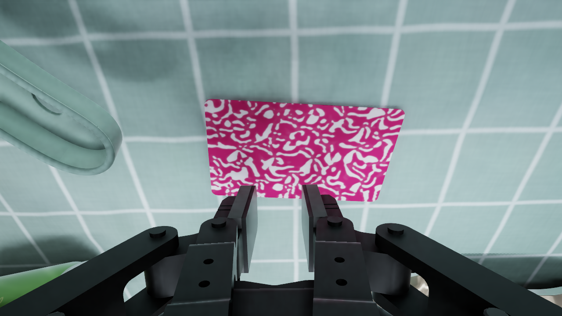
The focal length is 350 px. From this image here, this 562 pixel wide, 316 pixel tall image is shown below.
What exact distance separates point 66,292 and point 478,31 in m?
0.156

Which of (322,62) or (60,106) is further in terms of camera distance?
(322,62)

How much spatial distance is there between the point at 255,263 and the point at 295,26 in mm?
148

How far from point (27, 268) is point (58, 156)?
15.8 cm

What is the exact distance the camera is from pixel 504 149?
0.166 meters

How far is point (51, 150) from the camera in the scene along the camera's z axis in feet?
0.379

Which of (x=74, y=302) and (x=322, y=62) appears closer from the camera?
(x=74, y=302)

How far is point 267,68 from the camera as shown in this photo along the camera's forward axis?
0.141 m

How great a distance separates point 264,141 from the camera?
160 millimetres

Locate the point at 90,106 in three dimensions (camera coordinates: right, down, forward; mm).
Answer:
(-60, -16, 111)

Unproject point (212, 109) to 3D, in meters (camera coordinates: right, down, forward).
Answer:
(-0.029, -0.021, 0.150)

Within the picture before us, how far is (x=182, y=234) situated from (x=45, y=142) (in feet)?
0.335

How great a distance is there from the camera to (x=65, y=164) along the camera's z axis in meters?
0.114

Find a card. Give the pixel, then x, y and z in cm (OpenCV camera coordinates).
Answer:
(321,132), at (1.8, -1.1, 15.7)

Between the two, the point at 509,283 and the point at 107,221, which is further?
the point at 107,221

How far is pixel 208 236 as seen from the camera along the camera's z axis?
0.109 m

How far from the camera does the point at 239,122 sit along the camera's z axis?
154mm

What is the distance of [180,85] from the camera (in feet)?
0.476
